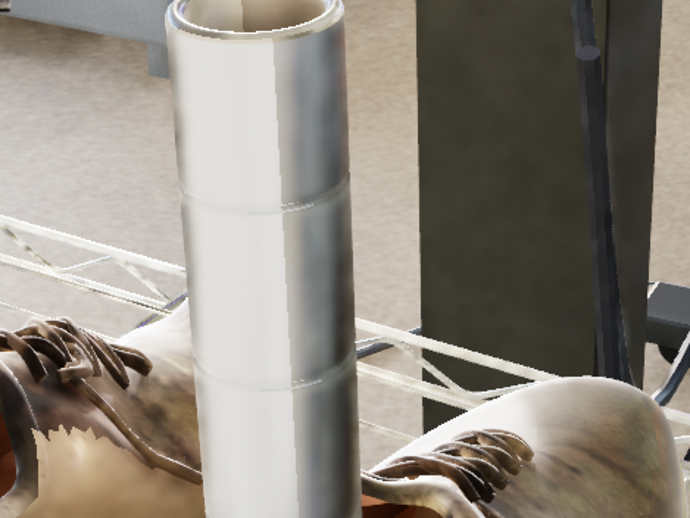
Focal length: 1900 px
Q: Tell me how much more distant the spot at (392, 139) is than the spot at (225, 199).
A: 211.0 centimetres.
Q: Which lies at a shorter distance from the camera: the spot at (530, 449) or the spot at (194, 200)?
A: The spot at (194, 200).
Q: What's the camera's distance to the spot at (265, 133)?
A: 23.0 centimetres.
